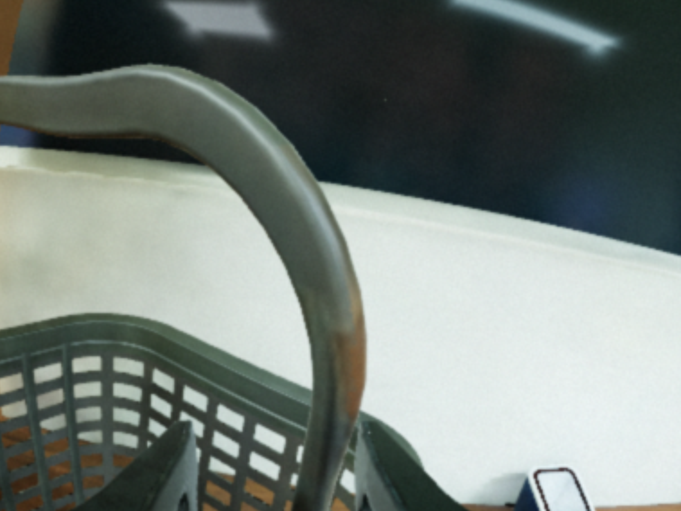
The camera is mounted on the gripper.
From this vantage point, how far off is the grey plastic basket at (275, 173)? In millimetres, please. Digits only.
93

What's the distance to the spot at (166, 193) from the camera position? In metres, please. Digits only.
0.529

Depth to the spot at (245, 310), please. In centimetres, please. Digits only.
55.8

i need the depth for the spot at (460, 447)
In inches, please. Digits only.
23.8

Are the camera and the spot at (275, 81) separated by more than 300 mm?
yes

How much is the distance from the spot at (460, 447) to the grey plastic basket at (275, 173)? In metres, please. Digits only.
0.598

